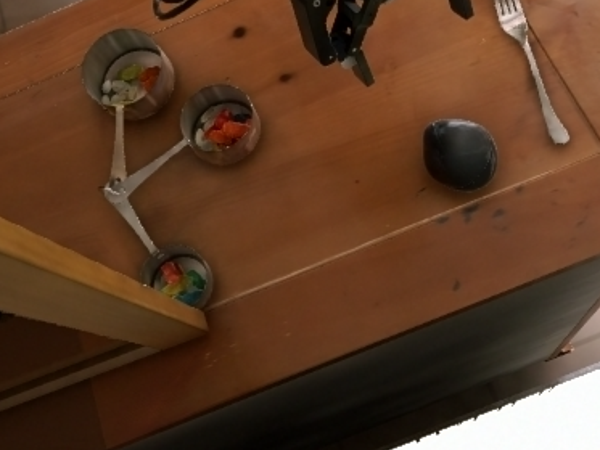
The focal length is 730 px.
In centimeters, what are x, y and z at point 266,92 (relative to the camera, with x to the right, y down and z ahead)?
(-3.4, -13.1, 72.1)

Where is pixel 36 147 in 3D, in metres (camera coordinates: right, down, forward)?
(-0.273, -0.081, 0.749)

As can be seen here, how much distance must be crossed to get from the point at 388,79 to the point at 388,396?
0.512 m

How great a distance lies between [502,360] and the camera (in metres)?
1.136

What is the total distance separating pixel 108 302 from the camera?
1.478 feet

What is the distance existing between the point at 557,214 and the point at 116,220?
0.403 metres

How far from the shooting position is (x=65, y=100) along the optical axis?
0.762 metres

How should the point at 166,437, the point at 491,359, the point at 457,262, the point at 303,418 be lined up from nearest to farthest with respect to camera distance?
the point at 457,262, the point at 166,437, the point at 303,418, the point at 491,359

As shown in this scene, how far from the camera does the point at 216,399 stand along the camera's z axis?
63.2 centimetres

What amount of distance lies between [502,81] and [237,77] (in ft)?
0.842

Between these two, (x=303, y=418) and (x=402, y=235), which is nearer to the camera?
(x=402, y=235)

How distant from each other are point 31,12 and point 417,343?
1618mm

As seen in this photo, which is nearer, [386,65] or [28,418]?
[28,418]

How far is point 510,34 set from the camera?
68.8 centimetres

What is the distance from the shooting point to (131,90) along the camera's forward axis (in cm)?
73.9

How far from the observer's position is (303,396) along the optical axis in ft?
2.616

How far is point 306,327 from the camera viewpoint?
25.12 inches

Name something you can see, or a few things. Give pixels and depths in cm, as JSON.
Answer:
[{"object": "metal utensil", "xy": [518, 32], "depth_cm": 68.7}, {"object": "large measuring cup", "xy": [94, 63], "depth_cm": 73.1}, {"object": "small measuring cup", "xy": [153, 262], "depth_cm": 66.4}]
